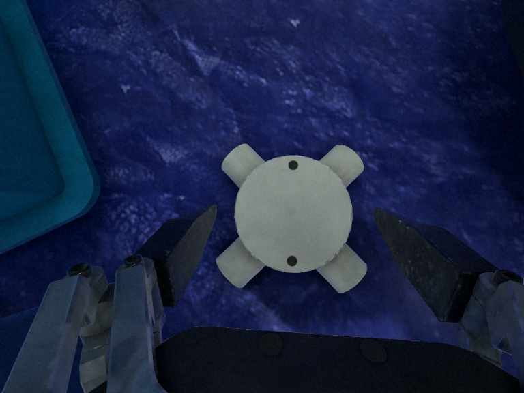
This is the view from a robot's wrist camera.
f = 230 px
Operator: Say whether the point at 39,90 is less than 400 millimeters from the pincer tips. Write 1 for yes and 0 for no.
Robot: 1
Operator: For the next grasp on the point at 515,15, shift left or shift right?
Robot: right
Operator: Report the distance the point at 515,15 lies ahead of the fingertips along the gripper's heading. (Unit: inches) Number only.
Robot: 1.0
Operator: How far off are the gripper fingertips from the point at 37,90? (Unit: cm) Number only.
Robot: 18.2
